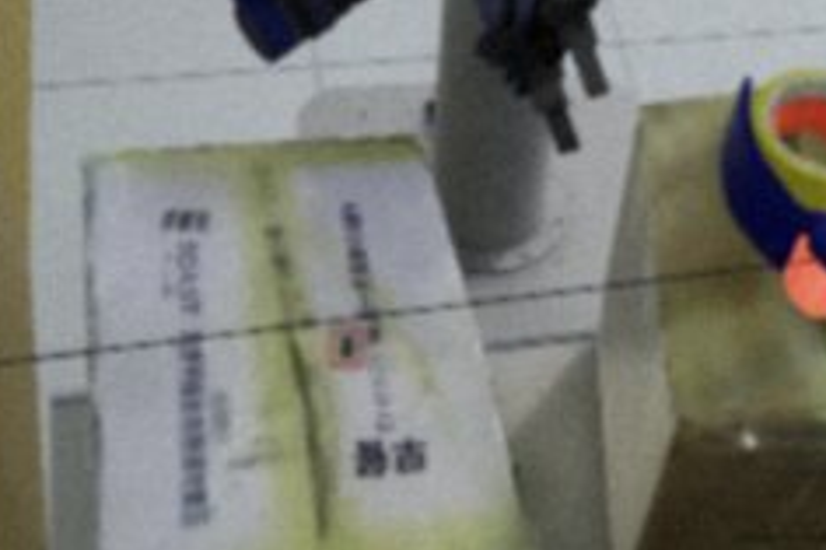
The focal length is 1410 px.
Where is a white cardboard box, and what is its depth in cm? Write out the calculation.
Pixel: (362, 429)
Edges: (88, 424), (496, 402)
Apparent size = sqrt((496 - 88)^2 + (424 - 402)^2) = 409 px
Actual size ≈ 27.3 cm
Depth = focal length * actual size / apparent size = 1410 * 27.3 / 409 = 94.1 cm
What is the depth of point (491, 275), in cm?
204.3
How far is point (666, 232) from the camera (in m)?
0.903
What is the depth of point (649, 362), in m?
0.915
